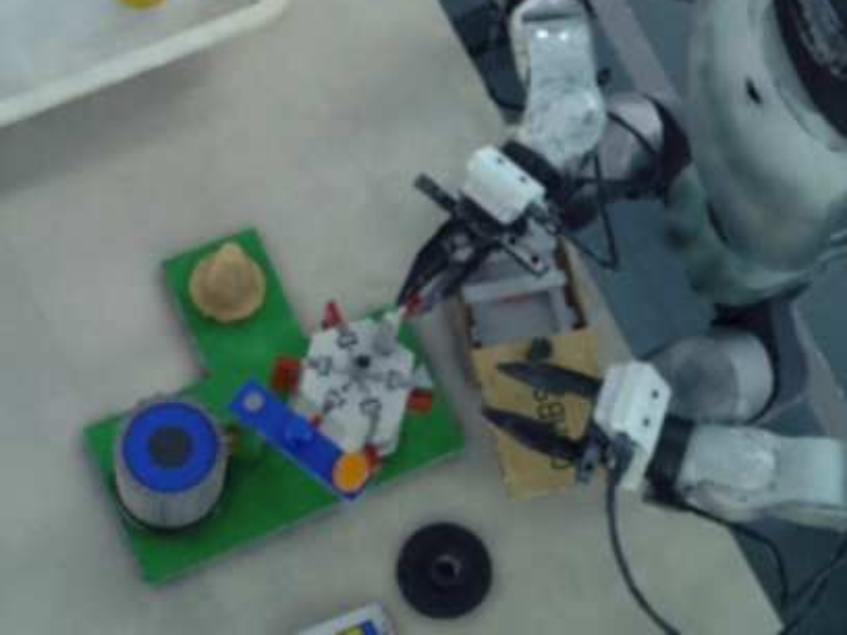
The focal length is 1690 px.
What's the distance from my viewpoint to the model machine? 112.6 cm, roughly.
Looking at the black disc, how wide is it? roughly 7.1 cm
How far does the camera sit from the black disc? About 124.7 cm from the camera.
